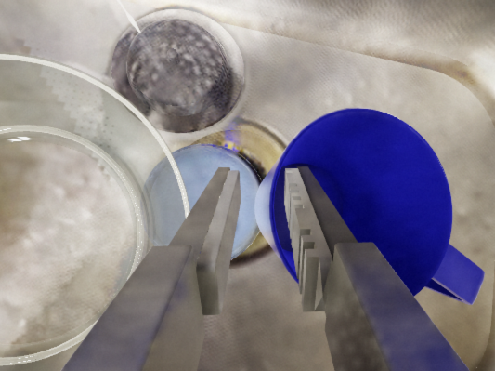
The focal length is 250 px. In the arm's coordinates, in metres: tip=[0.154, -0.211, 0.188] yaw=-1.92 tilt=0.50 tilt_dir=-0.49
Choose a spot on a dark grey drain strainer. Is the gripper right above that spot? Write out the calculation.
Dark grey drain strainer: pixel (184, 49)
Where the gripper would land: (253, 198)
Error right in the picture ≈ -0.044 m
Error up in the picture ≈ 0.098 m
Picture right, in the arm's axes = (cos(yaw), sin(yaw)) = (cos(-1.92), sin(-1.92)) = (-0.342, -0.940)
Picture up, in the arm's axes = (-sin(yaw), cos(yaw)) = (0.940, -0.342)
Move = error right × picture right + error up × picture up = -0.044 × (-0.342, -0.940) + 0.098 × (0.940, -0.342) = (0.107, 0.008) m
Target = tip + move = (0.154, -0.211) + (0.107, 0.008) = (0.261, -0.203) m
Distance to move = √(0.107² + 0.008²) = 0.107 m
Lined up (within 0.02 m)? 0.107 ≥ 0.02, so no
